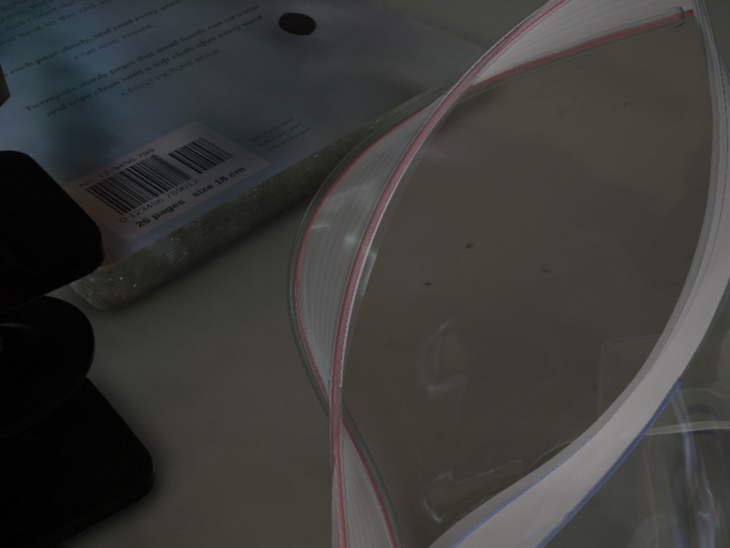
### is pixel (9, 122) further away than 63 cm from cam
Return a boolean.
false

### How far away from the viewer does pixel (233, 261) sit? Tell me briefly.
32.1 cm or so.

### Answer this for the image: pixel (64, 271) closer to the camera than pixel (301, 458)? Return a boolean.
true

